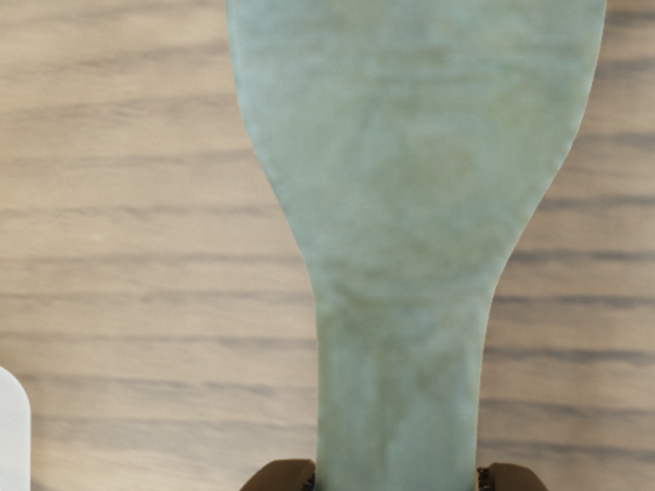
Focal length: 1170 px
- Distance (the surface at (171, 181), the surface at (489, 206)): 4 in
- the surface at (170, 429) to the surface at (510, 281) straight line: 2 in
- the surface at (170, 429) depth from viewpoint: 7 in
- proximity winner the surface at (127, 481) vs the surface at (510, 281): the surface at (510, 281)
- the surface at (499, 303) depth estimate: 6 in
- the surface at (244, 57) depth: 3 in
